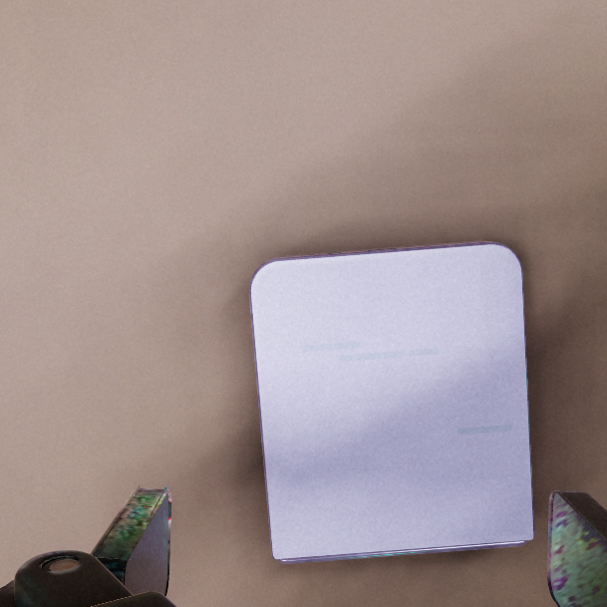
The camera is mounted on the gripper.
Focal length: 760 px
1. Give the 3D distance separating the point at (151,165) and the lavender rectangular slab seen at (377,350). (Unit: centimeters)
8.3 cm
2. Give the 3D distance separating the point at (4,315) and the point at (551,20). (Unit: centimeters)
17.8 cm
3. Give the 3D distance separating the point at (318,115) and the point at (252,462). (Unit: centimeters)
10.4 cm
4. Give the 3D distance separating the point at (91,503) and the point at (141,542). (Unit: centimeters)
10.9 cm
